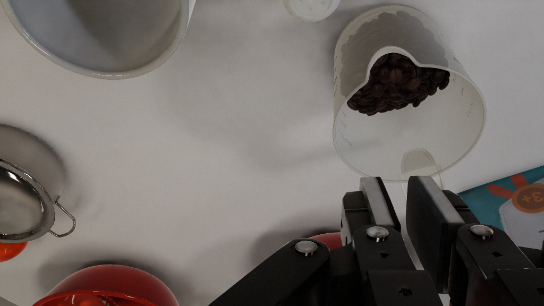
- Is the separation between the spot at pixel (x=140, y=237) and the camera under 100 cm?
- Yep
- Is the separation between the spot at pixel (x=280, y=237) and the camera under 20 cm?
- Nope
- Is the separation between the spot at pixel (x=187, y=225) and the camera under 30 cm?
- Nope
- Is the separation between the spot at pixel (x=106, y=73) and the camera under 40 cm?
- Yep
